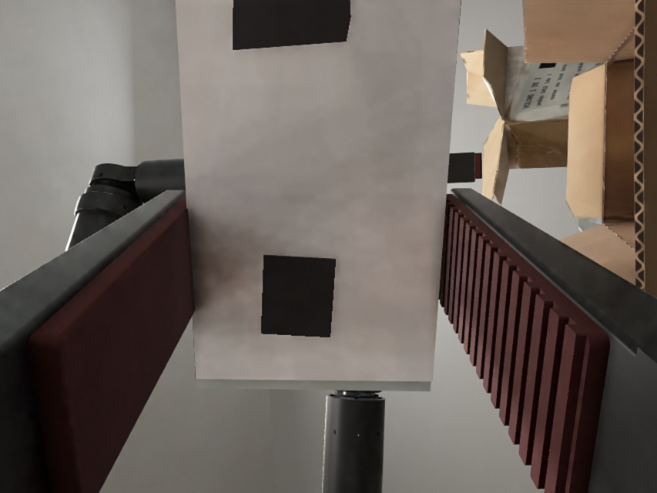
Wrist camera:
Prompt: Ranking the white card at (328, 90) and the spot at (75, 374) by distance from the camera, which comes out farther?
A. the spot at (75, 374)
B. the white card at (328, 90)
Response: B

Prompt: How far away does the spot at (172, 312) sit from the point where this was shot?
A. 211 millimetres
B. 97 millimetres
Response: B

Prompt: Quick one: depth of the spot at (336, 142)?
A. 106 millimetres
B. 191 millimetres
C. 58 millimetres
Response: A

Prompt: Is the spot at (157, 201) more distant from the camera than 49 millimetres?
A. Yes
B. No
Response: A

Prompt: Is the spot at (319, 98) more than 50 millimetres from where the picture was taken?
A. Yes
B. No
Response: A

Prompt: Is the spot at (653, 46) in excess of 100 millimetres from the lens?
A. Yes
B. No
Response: A

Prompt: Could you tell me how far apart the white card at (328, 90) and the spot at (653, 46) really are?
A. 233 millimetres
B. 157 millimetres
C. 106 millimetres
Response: B

